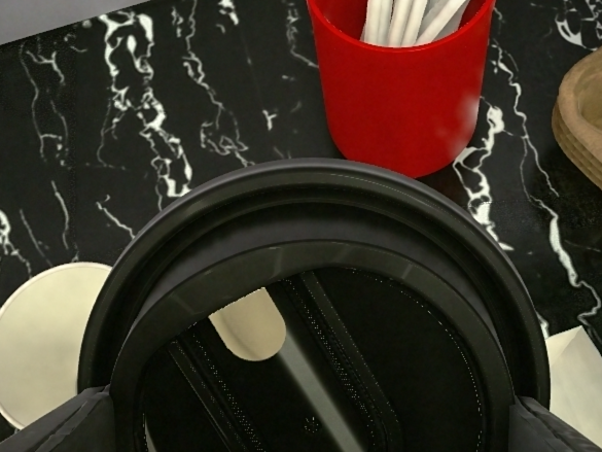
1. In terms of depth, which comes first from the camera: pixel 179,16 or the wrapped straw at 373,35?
wrapped straw at 373,35
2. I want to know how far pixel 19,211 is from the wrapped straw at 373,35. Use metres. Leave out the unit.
0.279
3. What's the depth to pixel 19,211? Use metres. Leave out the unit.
0.589
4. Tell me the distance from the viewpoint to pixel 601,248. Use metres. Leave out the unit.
0.528
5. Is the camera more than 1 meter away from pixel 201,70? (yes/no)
No
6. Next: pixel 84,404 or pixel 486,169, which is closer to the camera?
pixel 84,404
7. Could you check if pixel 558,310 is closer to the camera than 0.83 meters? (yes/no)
Yes
